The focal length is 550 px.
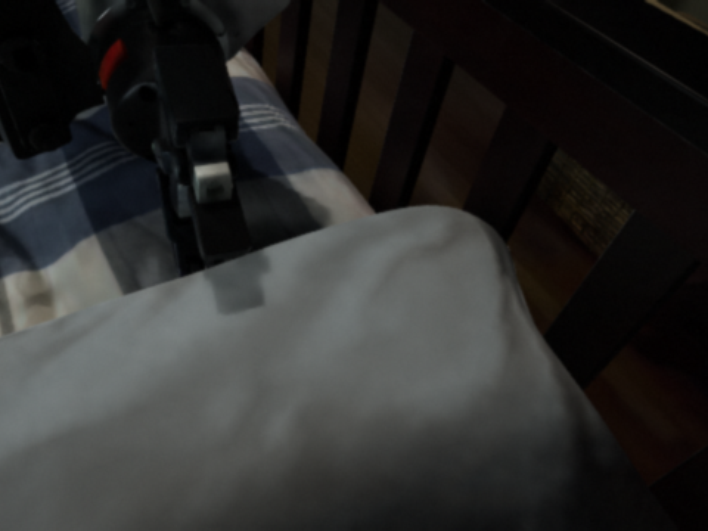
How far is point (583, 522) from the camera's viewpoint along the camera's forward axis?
0.20 metres

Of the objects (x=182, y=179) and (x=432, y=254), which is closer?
(x=182, y=179)

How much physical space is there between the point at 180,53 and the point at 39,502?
0.631 ft

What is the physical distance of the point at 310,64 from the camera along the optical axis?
195.2 cm

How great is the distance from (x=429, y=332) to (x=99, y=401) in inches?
5.69

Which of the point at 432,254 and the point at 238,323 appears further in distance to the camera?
the point at 432,254

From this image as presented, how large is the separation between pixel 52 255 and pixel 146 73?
18.0 cm

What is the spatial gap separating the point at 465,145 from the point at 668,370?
0.87m

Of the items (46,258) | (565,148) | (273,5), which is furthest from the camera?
(46,258)

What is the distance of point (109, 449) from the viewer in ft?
0.63

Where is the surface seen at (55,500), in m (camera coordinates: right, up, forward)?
(-0.097, -0.077, 0.176)

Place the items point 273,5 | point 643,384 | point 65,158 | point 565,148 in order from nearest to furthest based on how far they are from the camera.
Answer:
point 565,148 → point 273,5 → point 65,158 → point 643,384

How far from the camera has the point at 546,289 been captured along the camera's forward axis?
55.39 inches

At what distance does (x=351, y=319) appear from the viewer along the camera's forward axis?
256 millimetres

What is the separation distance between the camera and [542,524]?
19.7cm

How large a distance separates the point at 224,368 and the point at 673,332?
1436mm

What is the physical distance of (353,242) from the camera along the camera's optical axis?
0.980 ft

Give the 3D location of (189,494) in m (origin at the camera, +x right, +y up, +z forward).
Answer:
(-0.055, -0.076, 0.181)

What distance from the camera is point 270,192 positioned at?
43.5 cm

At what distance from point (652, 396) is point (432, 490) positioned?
48.71 inches

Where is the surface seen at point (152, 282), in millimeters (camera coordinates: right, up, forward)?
(-136, -11, 367)

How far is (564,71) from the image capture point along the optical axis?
0.29 meters
